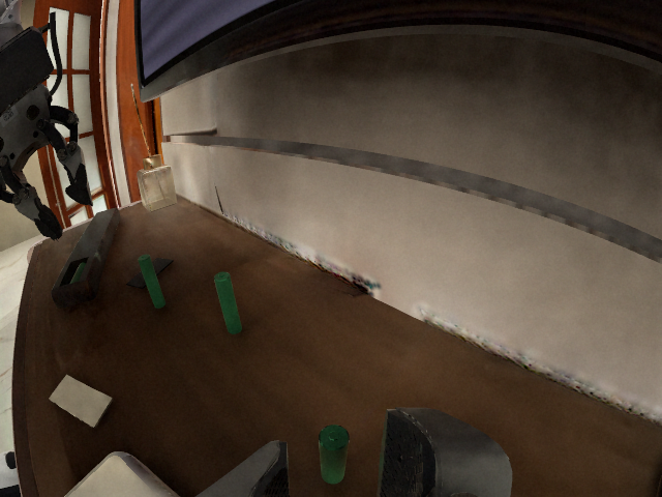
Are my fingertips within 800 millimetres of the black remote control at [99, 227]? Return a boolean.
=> True
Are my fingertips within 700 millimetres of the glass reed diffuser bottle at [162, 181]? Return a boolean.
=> True
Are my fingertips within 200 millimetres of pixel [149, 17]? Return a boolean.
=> False
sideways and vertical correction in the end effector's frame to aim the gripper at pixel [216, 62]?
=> 62 millimetres left and 168 millimetres up
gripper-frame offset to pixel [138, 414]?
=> 107 millimetres left, 22 millimetres down and 36 millimetres forward
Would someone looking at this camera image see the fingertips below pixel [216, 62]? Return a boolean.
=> True
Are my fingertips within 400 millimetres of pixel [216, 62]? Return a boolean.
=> True
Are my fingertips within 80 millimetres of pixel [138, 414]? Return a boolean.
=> False
